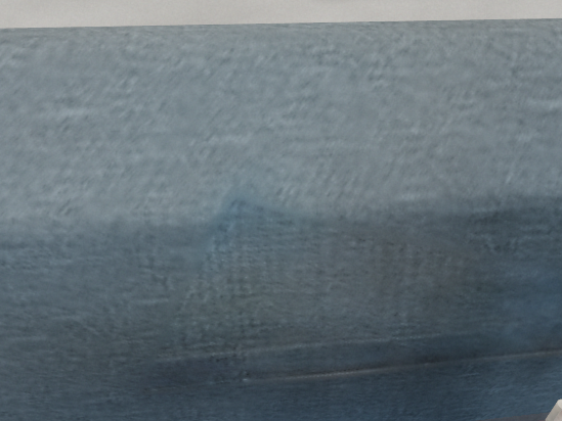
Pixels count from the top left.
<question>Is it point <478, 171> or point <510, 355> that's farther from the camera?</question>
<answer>point <510, 355></answer>
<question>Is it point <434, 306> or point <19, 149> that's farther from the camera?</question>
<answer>point <434, 306></answer>
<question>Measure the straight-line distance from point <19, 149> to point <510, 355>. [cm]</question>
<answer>34.6</answer>
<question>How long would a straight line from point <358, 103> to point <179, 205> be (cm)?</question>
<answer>11.2</answer>
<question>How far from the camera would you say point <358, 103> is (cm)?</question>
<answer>28.7</answer>
